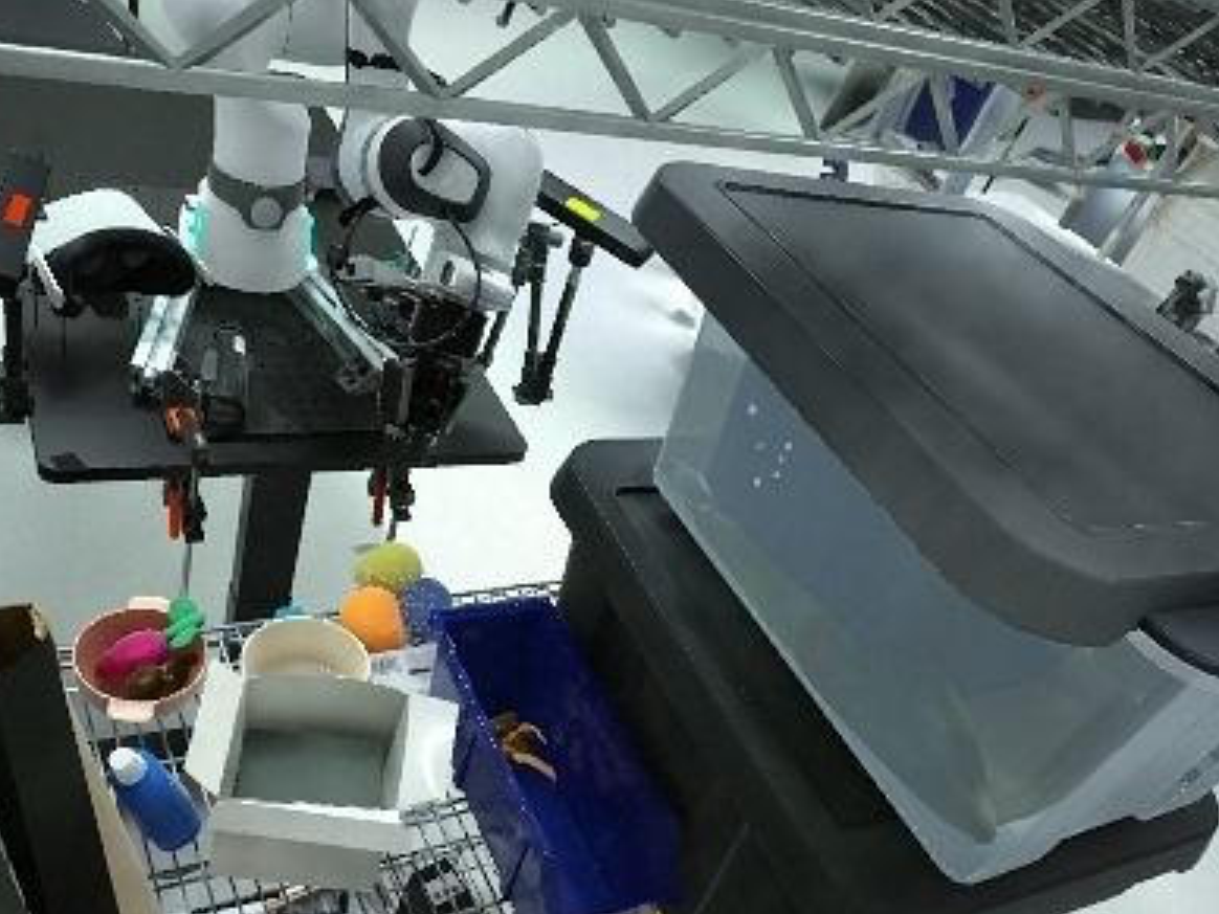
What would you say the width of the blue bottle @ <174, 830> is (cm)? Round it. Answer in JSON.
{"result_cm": 5}
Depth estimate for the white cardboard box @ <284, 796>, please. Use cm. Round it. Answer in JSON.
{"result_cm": 94}
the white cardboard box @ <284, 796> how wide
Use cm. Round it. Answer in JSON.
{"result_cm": 20}
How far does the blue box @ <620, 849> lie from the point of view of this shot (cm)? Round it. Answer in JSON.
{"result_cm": 103}
